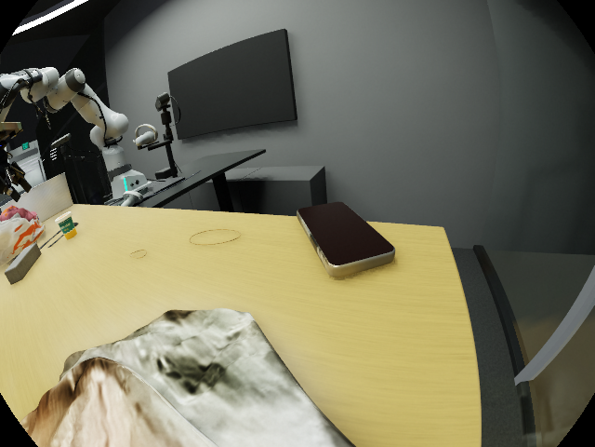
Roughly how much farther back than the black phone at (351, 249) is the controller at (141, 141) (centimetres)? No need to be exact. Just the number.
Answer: 44
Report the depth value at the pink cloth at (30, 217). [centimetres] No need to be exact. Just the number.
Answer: 40
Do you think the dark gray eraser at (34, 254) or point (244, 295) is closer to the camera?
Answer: point (244, 295)
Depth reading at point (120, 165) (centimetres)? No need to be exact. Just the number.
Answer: 86
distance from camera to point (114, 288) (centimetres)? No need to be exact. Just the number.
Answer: 22
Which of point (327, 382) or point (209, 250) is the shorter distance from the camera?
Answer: point (327, 382)
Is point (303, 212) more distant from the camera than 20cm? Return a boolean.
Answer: true
